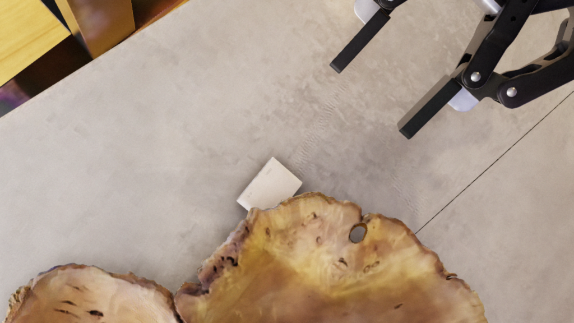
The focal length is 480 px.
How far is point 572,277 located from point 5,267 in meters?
0.397

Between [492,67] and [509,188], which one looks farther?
[509,188]

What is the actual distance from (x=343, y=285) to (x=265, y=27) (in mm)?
178

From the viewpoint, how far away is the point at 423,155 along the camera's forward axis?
35.2 cm

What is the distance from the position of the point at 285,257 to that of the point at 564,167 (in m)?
0.247

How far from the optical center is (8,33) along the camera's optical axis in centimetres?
98.6

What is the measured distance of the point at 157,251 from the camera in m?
0.300

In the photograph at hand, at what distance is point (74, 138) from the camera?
0.294m

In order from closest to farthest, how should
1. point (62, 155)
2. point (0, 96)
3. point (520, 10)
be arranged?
point (520, 10), point (62, 155), point (0, 96)

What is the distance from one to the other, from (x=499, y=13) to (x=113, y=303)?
0.241 meters

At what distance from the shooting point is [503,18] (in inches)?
8.71

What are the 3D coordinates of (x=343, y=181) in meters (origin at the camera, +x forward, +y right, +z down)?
(0.334, 0.039, 0.014)

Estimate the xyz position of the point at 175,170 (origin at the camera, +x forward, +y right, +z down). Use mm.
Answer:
(307, -71, 6)

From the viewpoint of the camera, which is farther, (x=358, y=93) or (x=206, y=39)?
(x=358, y=93)

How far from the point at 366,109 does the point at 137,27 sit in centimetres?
72.1

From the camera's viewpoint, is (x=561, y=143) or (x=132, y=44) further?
(x=561, y=143)

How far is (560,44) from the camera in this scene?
0.241 metres

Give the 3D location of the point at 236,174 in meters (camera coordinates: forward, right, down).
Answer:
(0.316, -0.033, 0.009)

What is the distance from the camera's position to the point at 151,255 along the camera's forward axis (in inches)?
11.75

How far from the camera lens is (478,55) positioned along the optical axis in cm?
23.1

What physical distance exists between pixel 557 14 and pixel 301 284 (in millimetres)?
306

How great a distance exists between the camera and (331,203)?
277 millimetres

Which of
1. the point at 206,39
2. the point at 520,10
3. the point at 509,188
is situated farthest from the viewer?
the point at 509,188
